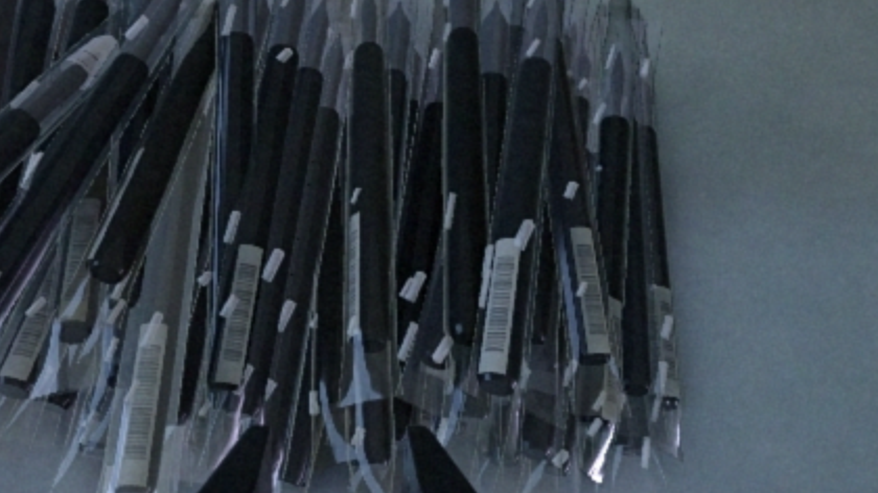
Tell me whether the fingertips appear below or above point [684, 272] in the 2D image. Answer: The fingertips appear below point [684, 272] in the 2D image.
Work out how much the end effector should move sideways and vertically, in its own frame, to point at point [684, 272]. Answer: Move the gripper 101 mm to the right and 39 mm down.
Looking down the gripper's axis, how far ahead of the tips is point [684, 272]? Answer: 113 mm in the pointing direction.
